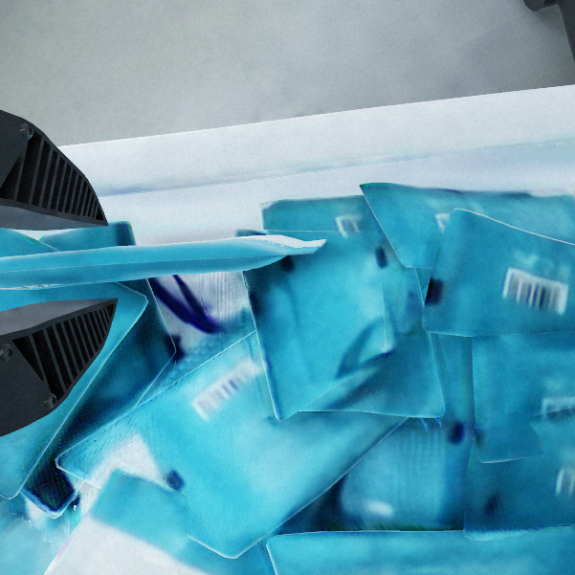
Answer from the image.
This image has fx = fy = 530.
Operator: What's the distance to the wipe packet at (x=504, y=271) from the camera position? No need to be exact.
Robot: The depth is 18 cm.
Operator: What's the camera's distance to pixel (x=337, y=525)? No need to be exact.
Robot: About 21 cm.
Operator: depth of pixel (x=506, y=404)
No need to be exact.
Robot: About 18 cm from the camera.
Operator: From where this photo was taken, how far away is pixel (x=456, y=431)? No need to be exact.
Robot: 19 cm.
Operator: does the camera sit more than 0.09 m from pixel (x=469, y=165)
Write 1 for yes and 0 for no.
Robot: 1
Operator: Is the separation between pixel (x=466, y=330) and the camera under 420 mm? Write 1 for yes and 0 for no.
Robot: 1
